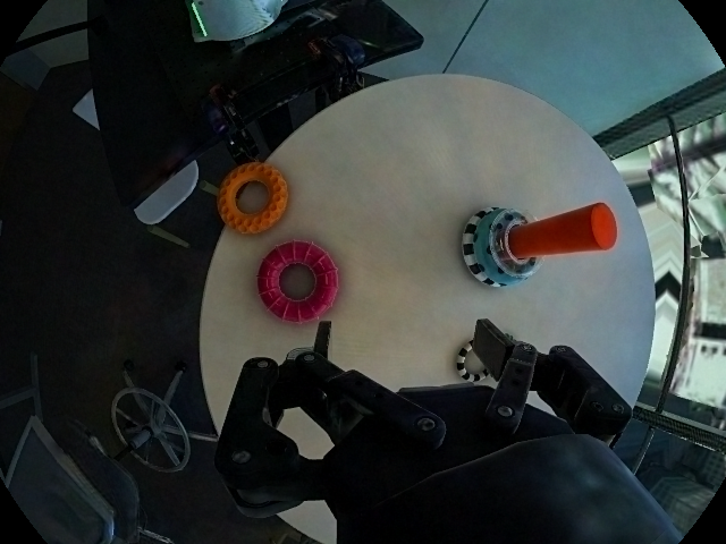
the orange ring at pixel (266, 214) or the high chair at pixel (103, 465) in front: the orange ring
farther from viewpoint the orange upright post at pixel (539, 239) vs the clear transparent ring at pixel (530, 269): the clear transparent ring
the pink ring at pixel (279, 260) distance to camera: 308mm
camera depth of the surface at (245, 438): 67mm
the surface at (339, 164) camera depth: 345mm
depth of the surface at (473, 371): 359mm
